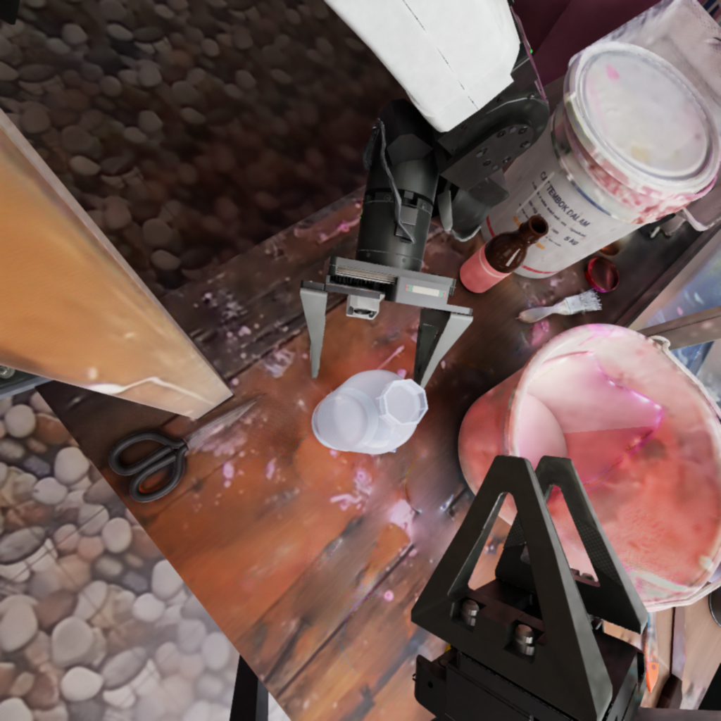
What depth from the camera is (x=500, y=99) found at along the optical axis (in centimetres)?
19.4

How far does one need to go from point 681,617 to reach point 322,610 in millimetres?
478

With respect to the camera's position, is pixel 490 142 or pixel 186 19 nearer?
pixel 490 142

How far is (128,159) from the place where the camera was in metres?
1.143

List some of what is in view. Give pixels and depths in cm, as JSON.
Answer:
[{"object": "white paintbrush", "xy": [565, 303], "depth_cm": 51.9}, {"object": "knife", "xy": [675, 698], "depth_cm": 42.0}, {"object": "water bottle", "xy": [356, 413], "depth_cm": 22.2}, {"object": "brown bottle", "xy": [514, 249], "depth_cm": 40.0}, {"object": "red lid", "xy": [607, 279], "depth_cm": 55.9}, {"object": "scissors", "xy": [145, 468], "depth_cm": 34.4}]

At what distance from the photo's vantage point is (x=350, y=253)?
0.461 m

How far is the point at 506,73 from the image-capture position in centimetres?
17.8

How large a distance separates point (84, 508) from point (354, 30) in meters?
1.173

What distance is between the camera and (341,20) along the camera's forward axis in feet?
4.930

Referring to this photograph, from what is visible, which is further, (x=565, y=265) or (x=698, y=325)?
(x=565, y=265)

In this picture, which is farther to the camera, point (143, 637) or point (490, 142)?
point (143, 637)

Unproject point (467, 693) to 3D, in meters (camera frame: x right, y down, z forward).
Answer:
(0.039, 0.121, 0.127)

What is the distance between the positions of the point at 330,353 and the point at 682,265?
59.6cm

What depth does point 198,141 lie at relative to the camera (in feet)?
3.993

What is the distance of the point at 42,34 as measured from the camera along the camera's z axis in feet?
3.826

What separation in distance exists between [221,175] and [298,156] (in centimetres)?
29.3

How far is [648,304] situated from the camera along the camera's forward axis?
1.720 ft

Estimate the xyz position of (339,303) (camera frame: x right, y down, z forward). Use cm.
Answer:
(-2.6, -7.2, 44.1)
